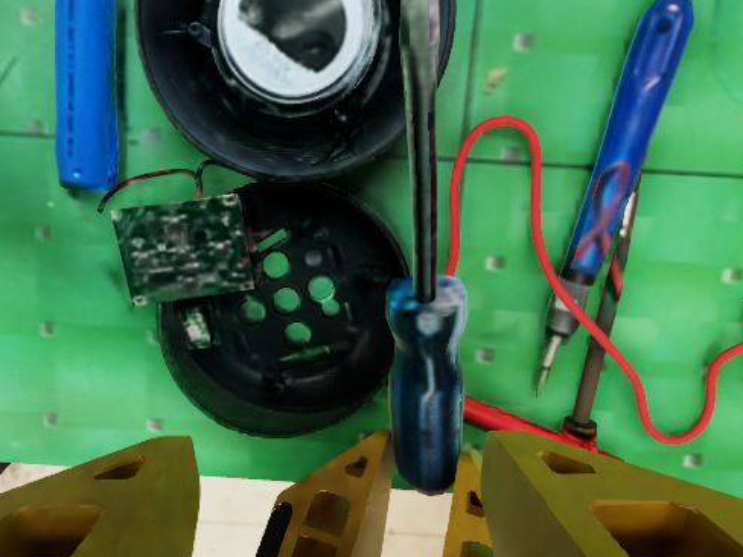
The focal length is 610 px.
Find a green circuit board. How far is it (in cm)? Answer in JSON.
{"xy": [172, 251], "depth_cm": 22.1}
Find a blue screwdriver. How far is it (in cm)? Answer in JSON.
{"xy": [430, 439], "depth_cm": 16.0}
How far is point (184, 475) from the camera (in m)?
0.088
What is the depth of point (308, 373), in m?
0.252
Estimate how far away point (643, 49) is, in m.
0.209
